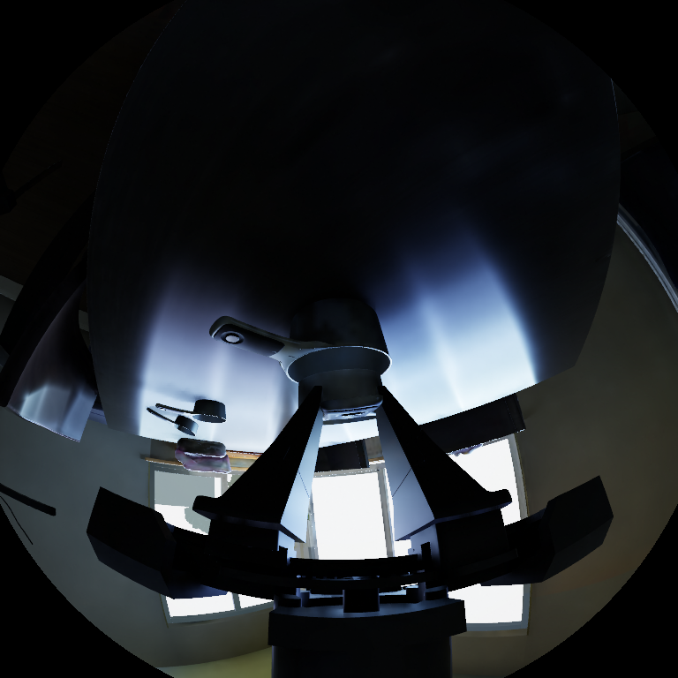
measured depth of the largest silver measuring cup at 348,321 (mm)	186
measured depth of point 267,464 (mm)	74
measured depth of point 90,482 (mm)	832
measured depth of point 561,229 (mm)	140
